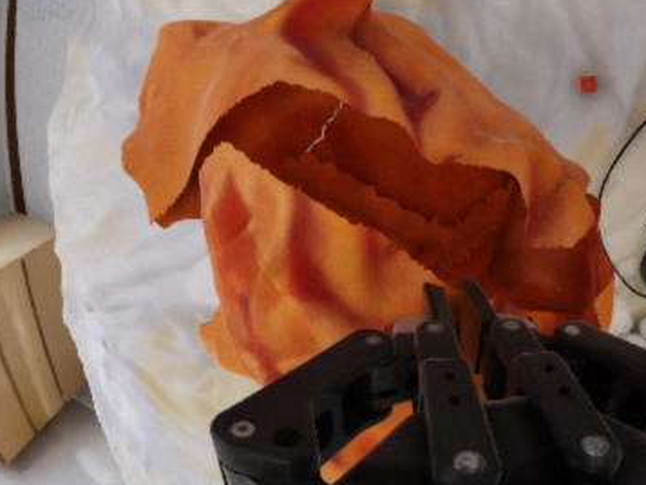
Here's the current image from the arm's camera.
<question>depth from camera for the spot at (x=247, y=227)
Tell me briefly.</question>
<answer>The camera is 194 millimeters from the spot at (x=247, y=227).</answer>
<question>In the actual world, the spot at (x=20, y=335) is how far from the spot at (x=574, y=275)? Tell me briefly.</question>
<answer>Best guess: 1837 millimeters.</answer>
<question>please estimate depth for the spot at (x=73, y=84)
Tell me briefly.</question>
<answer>I'd say 526 millimeters.</answer>
